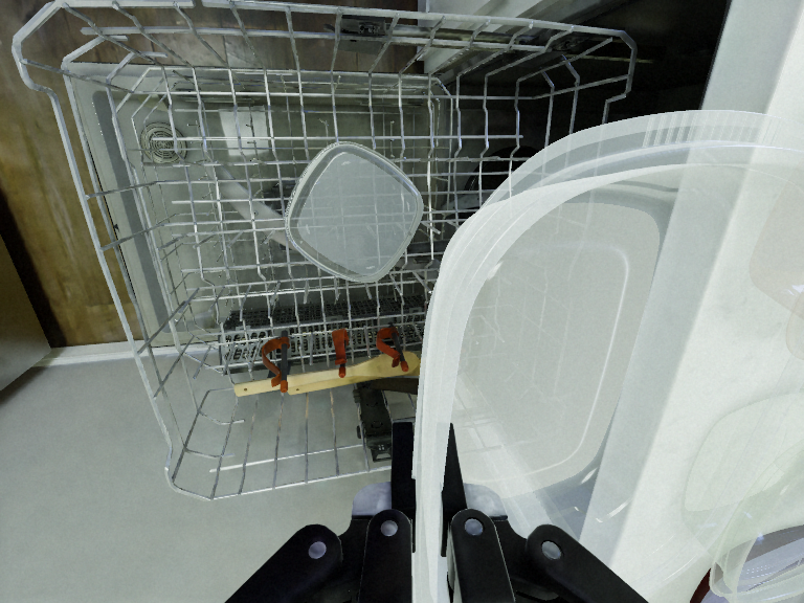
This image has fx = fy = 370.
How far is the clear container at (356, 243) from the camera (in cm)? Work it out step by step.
Physical size ≈ 15.6 cm
Opposite edges: (317, 266), (388, 159)
Size in the image = √((388 − 317)² + (266 − 159)²) = 128 px
Depth = focal length × physical size / size in the image = 370 × 15.6 / 128 = 45.1 cm
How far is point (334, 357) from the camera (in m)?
0.772
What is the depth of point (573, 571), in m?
0.088
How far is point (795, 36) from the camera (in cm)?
17.8
